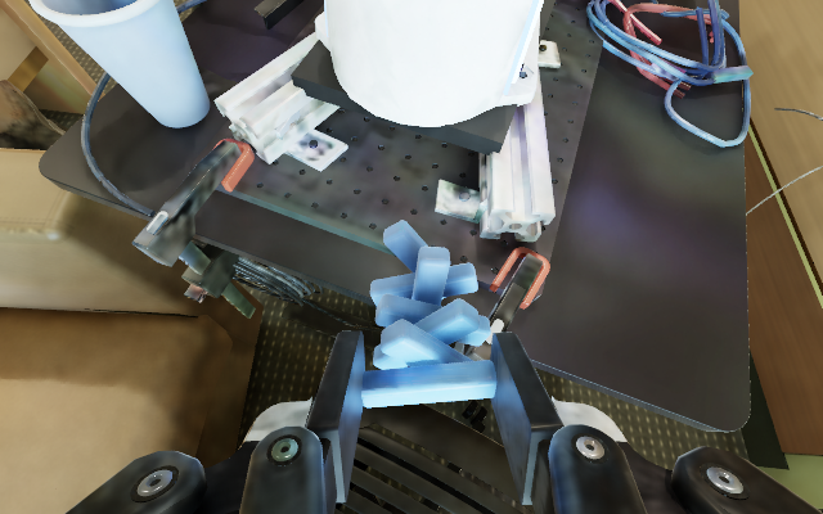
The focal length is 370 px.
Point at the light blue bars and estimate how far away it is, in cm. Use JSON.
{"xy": [426, 341], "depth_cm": 10.5}
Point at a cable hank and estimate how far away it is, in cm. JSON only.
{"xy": [665, 54], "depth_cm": 36.6}
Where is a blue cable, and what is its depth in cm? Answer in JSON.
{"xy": [85, 121], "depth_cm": 30.5}
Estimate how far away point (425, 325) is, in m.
0.114
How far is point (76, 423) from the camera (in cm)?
49.0
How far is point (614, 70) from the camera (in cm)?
40.2
